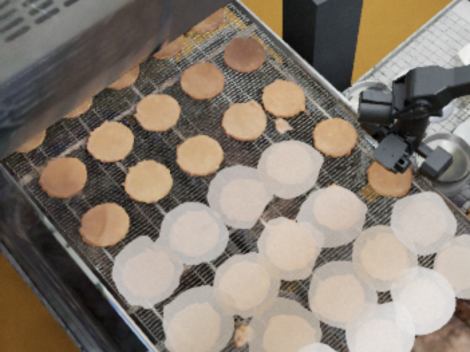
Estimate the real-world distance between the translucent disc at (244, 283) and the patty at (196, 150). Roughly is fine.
0.3 meters
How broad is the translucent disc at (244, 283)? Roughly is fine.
0.1 meters
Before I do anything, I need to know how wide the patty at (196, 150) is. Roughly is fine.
0.1 meters
